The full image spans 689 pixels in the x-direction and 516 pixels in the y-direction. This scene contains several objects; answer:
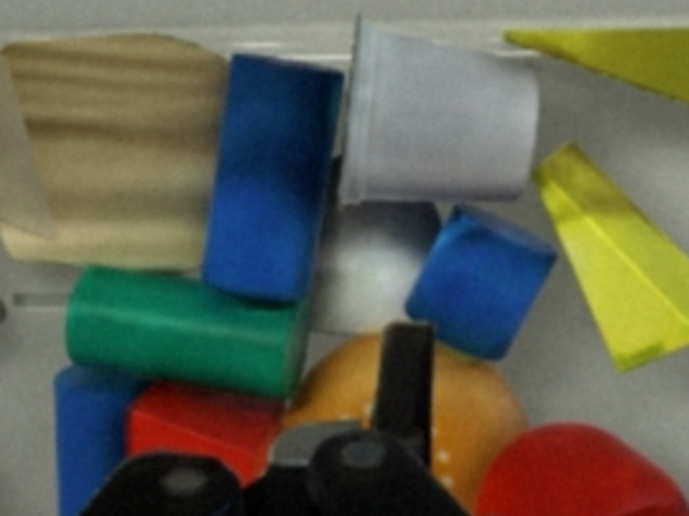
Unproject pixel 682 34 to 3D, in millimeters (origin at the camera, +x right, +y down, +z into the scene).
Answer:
(78, -52, 257)

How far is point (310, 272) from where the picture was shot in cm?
29.7

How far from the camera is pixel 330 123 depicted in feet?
0.939

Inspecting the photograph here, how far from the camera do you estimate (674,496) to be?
0.924ft

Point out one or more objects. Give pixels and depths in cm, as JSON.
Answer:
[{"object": "green cylinder", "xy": [261, 361], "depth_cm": 29.3}, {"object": "white coffee pod", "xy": [478, 151], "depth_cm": 26.4}, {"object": "natural wood block", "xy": [103, 108], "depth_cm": 30.4}, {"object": "yellow toy wedge", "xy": [631, 305], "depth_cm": 27.4}, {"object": "small blue block", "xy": [483, 284], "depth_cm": 28.1}]

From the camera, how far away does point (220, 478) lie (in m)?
0.117

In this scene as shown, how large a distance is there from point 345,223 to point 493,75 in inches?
2.51

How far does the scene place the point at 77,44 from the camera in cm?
30.2

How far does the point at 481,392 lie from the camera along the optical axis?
0.982 feet

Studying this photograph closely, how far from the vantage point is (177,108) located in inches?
11.78

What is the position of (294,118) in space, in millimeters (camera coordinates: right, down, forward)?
(-12, -34, 279)

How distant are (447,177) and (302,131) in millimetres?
39

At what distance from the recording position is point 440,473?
29.9cm
